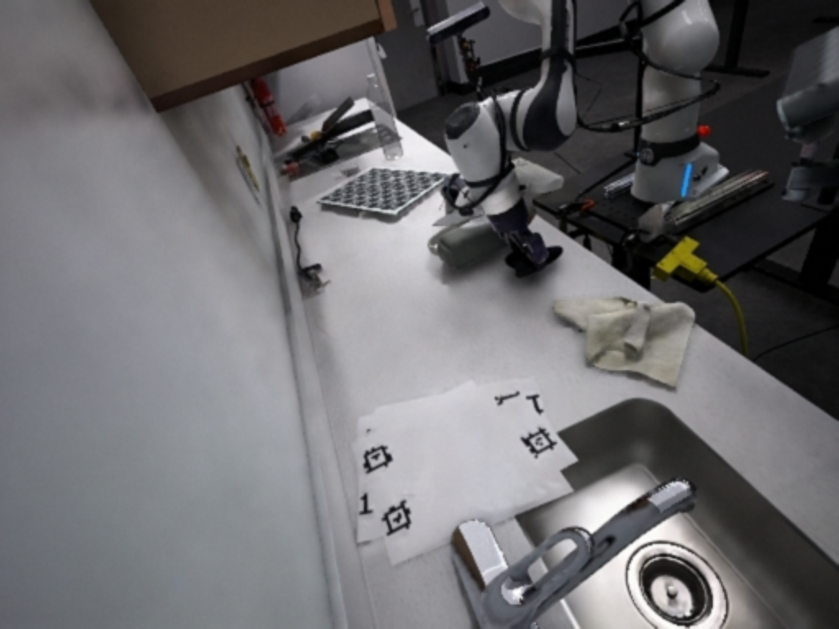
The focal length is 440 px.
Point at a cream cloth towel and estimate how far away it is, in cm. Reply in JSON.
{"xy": [634, 323], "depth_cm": 70.0}
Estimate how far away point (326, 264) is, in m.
1.185
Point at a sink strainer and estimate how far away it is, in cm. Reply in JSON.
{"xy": [675, 592], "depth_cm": 58.9}
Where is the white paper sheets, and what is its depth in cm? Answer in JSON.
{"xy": [417, 492], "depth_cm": 61.7}
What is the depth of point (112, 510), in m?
0.213
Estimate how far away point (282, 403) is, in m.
0.579
